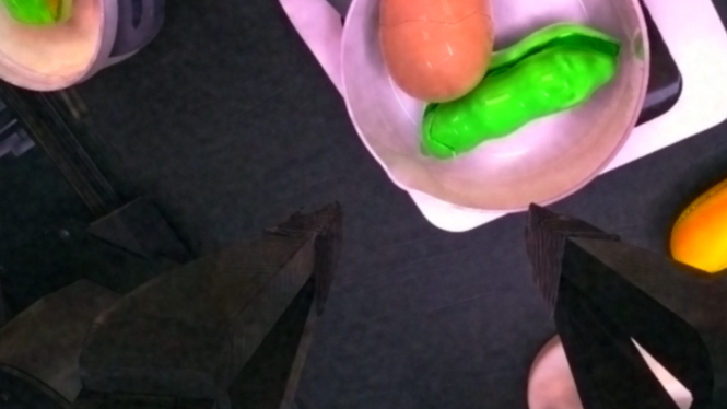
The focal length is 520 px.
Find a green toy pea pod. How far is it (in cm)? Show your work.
Pixel: (508, 95)
Endpoints: (419, 143), (608, 54)
Apparent span = sqrt((608 - 419)^2 + (143 - 54)^2) = 209 px
True span ≈ 8.1 cm
Distance = focal length * true span / apparent span = 520 * 8.1 / 209 = 20.2 cm
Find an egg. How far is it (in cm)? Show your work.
Pixel: (444, 25)
Endpoints: (379, 19), (492, 19)
Apparent span = 492 - 379 = 113 px
True span ≈ 4.1 cm
Distance = focal length * true span / apparent span = 520 * 4.1 / 113 = 18.9 cm
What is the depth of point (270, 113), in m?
0.312
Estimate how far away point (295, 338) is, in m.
0.117
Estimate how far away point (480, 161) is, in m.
0.240
